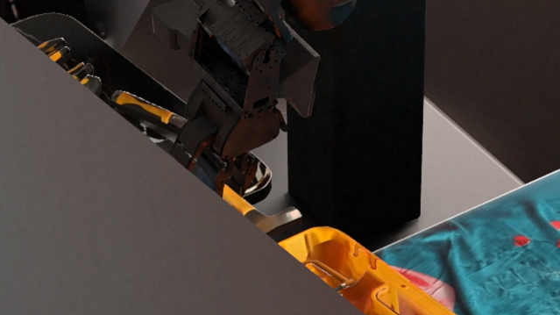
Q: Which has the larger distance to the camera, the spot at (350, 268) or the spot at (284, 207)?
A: spot at (284, 207)
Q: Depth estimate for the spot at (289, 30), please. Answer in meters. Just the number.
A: 1.91
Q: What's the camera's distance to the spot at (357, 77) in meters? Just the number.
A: 2.48
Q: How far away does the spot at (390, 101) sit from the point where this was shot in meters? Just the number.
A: 2.53
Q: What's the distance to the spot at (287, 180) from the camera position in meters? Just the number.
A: 2.75
